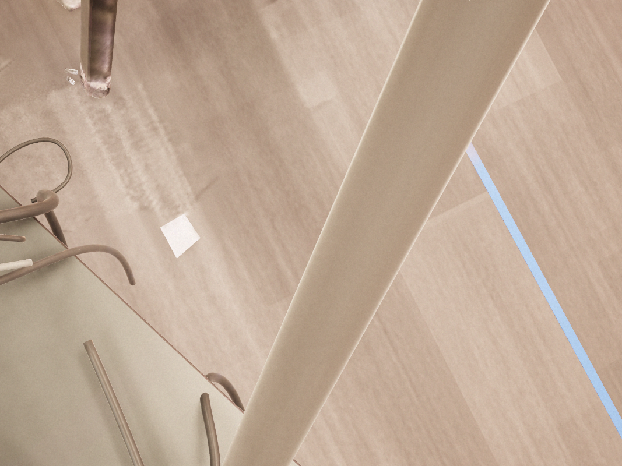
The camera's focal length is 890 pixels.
depth from camera for the spot at 434,41
I need it in cm.
about 27.5 centimeters
What is the depth value of the spot at 516,39 (cm)?
about 26.2 centimeters
distance camera the spot at 537,10
I need it in cm.
about 25.6 centimeters
Looking at this photo, is the spot at 406,83 farther from the camera than the spot at 340,248? True or false?
false
